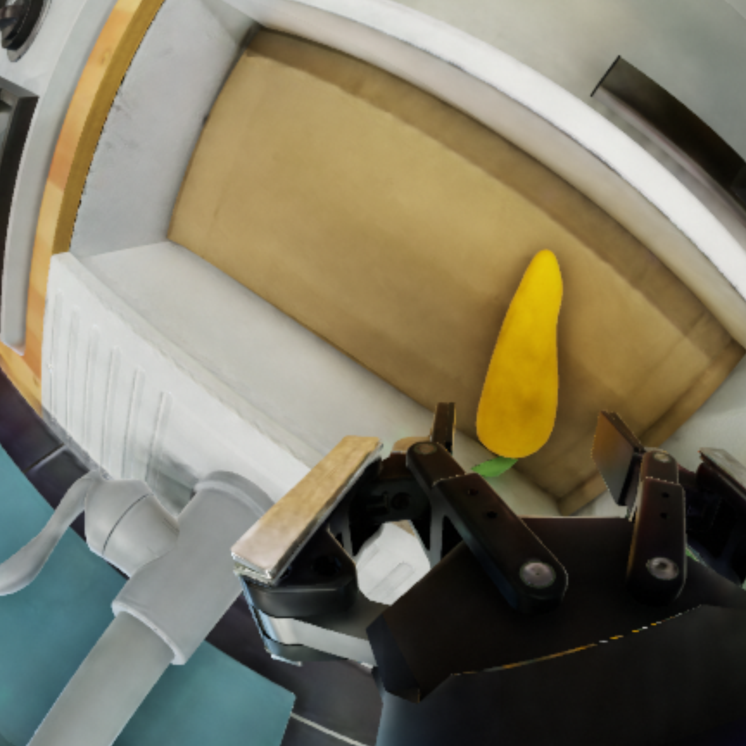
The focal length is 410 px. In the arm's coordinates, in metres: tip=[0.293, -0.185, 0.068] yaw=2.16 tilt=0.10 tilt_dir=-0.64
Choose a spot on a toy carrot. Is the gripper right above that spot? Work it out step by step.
Toy carrot: pixel (527, 337)
Where the gripper would land: (523, 397)
Error right in the picture ≈ -0.001 m
Error up in the picture ≈ 0.029 m
Picture right, in the arm's axes = (cos(yaw), sin(yaw)) = (cos(2.16), sin(2.16)) = (-0.556, 0.831)
Picture up, in the arm's axes = (-sin(yaw), cos(yaw)) = (-0.831, -0.556)
Move = error right × picture right + error up × picture up = -0.001 × (-0.556, 0.831) + 0.029 × (-0.831, -0.556) = (-0.024, -0.017) m
New position = tip + move = (0.293, -0.185) + (-0.024, -0.017) = (0.269, -0.202) m
Distance to move = √((-0.024)² + (-0.017)²) = 0.029 m
Lined up (within 0.02 m)? 0.029 ≥ 0.02, so no
